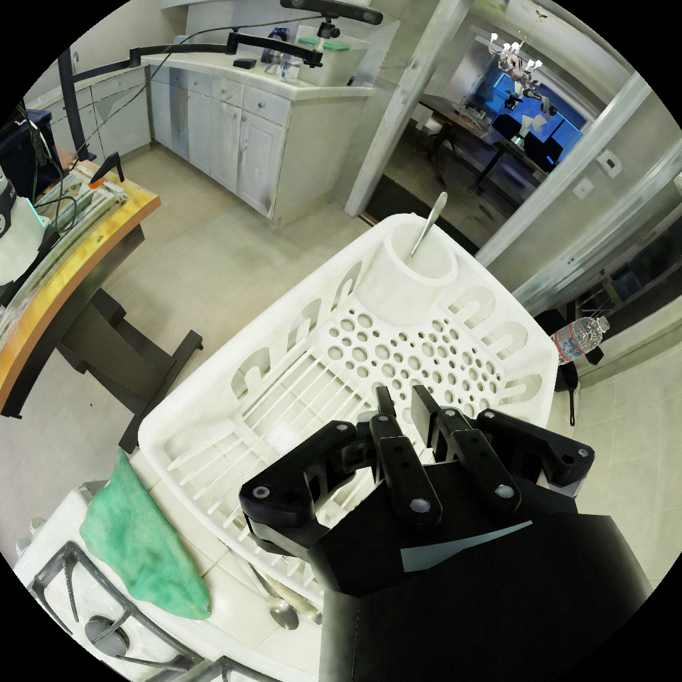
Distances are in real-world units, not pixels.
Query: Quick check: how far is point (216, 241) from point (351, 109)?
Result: About 110.1 cm apart.
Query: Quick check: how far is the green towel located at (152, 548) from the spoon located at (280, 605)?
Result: About 16.1 cm apart.
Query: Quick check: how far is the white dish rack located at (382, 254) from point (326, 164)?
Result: About 149.5 cm apart.
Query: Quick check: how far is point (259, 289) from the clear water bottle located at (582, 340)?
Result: About 139.5 cm apart.
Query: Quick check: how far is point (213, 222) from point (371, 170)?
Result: About 105.0 cm apart.
